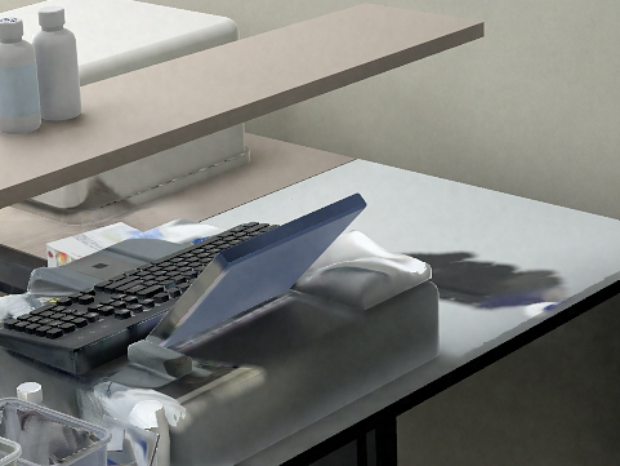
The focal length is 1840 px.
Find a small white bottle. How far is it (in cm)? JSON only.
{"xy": [13, 57], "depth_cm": 181.6}
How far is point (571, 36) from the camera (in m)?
2.632
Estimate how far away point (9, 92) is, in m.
1.827
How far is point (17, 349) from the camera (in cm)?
209.4
